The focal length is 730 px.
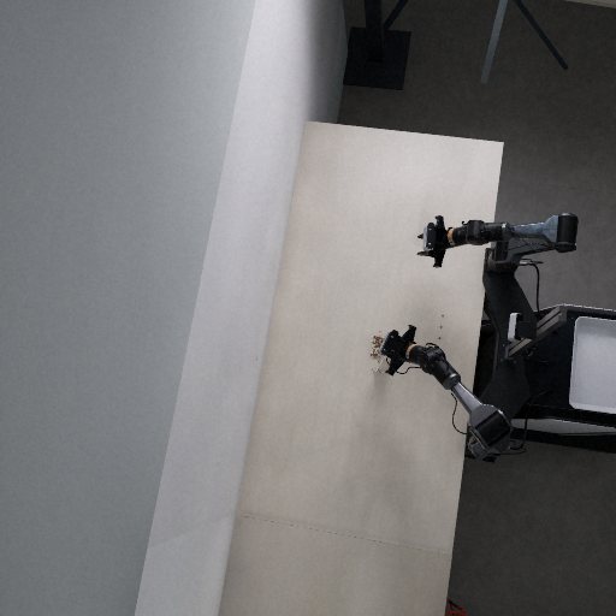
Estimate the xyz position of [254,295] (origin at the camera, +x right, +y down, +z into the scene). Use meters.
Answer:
(-0.162, -0.038, 2.216)

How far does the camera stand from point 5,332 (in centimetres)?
87.8

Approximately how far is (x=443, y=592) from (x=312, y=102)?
1761 mm

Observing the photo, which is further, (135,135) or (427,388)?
(427,388)

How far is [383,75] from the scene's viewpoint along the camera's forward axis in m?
3.442

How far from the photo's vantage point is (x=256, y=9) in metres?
1.781

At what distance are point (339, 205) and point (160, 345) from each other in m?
1.290

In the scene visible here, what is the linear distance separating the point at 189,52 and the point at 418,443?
1.499m

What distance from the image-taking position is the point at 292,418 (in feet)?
8.057

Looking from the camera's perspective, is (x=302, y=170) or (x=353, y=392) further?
(x=302, y=170)

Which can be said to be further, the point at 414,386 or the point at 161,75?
the point at 414,386

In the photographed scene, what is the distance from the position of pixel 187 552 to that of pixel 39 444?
0.969 meters

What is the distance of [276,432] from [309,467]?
161mm

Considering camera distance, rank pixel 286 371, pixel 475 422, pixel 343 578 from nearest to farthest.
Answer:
pixel 475 422, pixel 343 578, pixel 286 371

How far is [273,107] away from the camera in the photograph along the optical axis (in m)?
2.111

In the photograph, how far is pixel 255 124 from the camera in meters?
1.931

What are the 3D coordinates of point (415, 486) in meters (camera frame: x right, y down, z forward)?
(0.349, 0.579, 2.369)

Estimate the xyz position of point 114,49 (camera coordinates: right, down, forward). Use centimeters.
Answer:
(-27.9, -37.3, 105.8)

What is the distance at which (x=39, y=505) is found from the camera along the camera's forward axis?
1.028 meters

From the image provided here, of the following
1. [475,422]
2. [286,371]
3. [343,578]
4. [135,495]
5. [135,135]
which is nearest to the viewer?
[135,135]

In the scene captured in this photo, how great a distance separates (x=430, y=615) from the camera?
7.517 ft

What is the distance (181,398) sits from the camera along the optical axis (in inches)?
63.91

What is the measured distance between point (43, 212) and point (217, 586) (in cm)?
167.9
